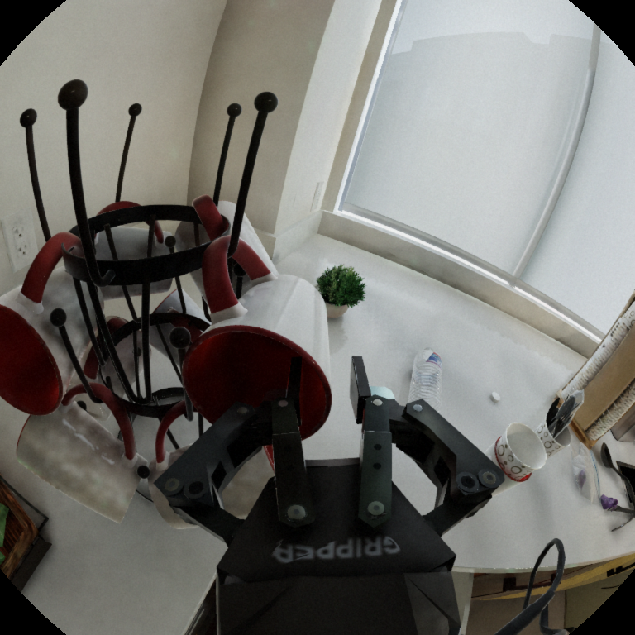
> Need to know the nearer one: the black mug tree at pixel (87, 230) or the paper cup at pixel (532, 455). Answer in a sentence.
The black mug tree at pixel (87, 230) and the paper cup at pixel (532, 455) differ in depth, and the closer of them is the black mug tree.
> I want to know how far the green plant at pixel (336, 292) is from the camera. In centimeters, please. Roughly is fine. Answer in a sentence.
In camera coordinates, the green plant at pixel (336, 292) has a depth of 62 cm.
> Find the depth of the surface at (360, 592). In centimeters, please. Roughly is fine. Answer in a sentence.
The distance from the camera to the surface at (360, 592) is 4 cm.
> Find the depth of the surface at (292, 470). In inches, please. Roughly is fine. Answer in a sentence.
In camera coordinates, the surface at (292, 470) has a depth of 3 in.
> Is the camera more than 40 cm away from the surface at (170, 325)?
No.
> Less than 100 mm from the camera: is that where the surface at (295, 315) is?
No.
